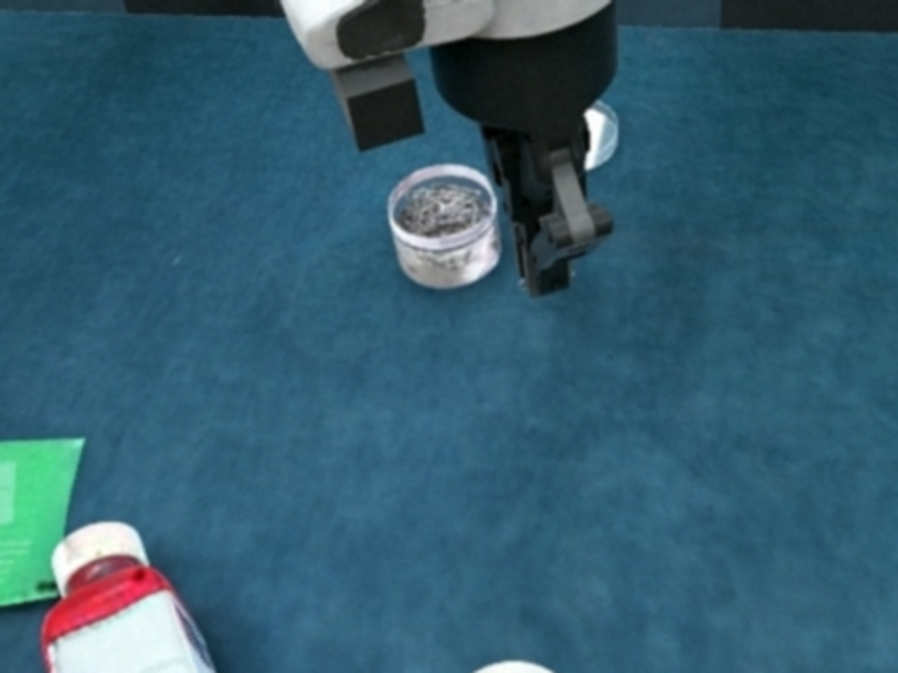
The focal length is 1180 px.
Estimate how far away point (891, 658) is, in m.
0.488
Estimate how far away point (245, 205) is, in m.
0.718
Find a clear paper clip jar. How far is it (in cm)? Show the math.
Location: (436, 265)
Edges: (436, 165), (453, 287)
Size in the image = sqrt((453 - 436)**2 + (287 - 165)**2) = 123 px
Physical size ~ 7.0 cm
Distance from the camera = focal length * physical size / size in the image = 1180 * 7.0 / 123 = 67.2 cm
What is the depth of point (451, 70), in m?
0.448
